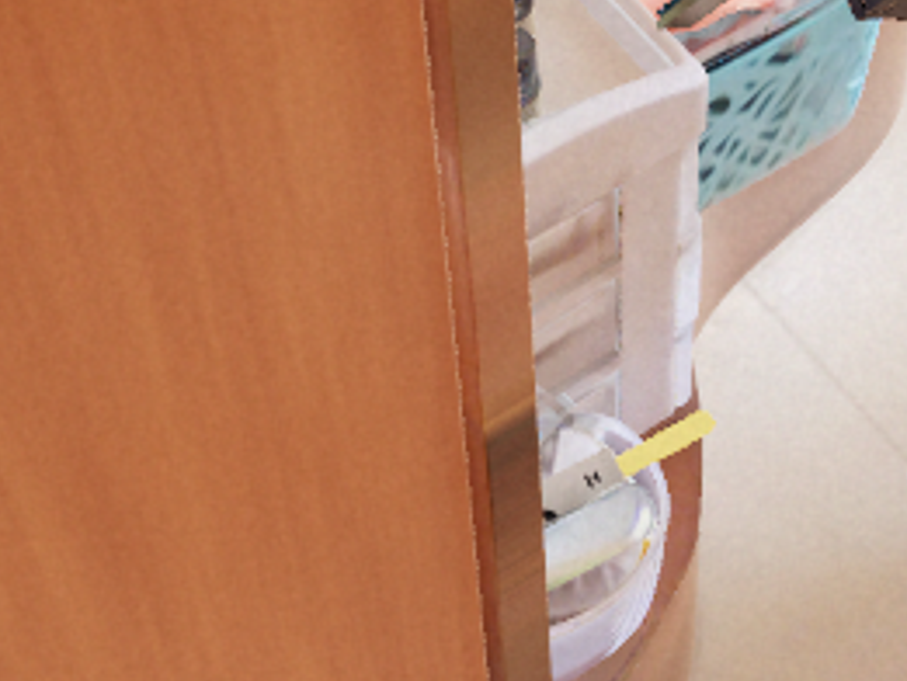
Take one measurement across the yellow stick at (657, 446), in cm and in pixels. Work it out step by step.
Physical size: about 4.7 cm
Edge pixels: (618, 467), (712, 418)
Size in the image = sqrt((712 - 618)^2 + (467 - 418)^2) = 106 px
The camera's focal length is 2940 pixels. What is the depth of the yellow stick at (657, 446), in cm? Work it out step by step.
Distance from the camera = focal length * physical size / size in the image = 2940 * 4.7 / 106 = 130.4 cm
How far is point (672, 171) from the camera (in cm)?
123.0
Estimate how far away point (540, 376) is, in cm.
132.1
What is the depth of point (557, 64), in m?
1.227
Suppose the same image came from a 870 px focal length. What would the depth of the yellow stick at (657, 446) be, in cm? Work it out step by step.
Distance from the camera = focal length * physical size / size in the image = 870 * 4.7 / 106 = 38.6 cm
